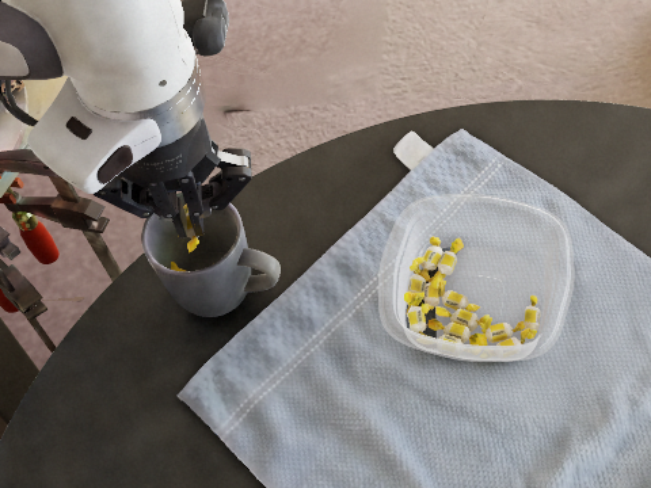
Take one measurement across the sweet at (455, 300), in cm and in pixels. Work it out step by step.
Physical span ~ 3.9 cm
Opposite edges: (438, 287), (469, 311)
Span in the image = sqrt((469 - 438)**2 + (311 - 287)**2) = 39 px
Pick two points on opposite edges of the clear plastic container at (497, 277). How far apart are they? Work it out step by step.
Physical span ~ 18.1 cm
Opposite edges: (378, 277), (574, 277)
Span in the image = 574 - 378 = 196 px
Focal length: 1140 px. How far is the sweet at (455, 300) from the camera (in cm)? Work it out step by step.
Distance = focal length * physical span / span in the image = 1140 * 3.9 / 39 = 114.0 cm
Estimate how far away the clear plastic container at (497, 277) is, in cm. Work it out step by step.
Distance = focal length * physical span / span in the image = 1140 * 18.1 / 196 = 105.3 cm
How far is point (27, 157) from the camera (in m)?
1.109
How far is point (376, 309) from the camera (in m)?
1.095
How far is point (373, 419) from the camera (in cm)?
103.0
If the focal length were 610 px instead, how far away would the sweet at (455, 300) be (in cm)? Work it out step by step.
Distance = focal length * physical span / span in the image = 610 * 3.9 / 39 = 61.0 cm
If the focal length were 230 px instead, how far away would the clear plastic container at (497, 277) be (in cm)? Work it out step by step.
Distance = focal length * physical span / span in the image = 230 * 18.1 / 196 = 21.2 cm
